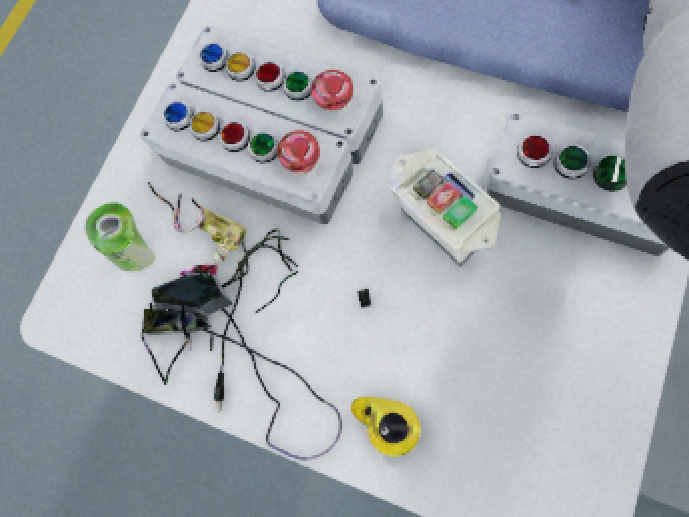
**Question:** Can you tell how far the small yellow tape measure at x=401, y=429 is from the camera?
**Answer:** 57.5 cm.

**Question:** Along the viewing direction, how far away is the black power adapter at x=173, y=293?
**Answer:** 62.6 cm.

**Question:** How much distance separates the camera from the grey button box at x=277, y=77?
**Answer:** 63.0 cm.

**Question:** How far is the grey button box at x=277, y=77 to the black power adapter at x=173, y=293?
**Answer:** 23.4 cm.

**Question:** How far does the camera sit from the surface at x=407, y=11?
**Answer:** 67.0 cm.

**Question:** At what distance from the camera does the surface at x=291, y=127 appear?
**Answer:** 62.4 cm.

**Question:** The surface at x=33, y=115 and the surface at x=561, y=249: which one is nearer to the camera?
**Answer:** The surface at x=561, y=249.

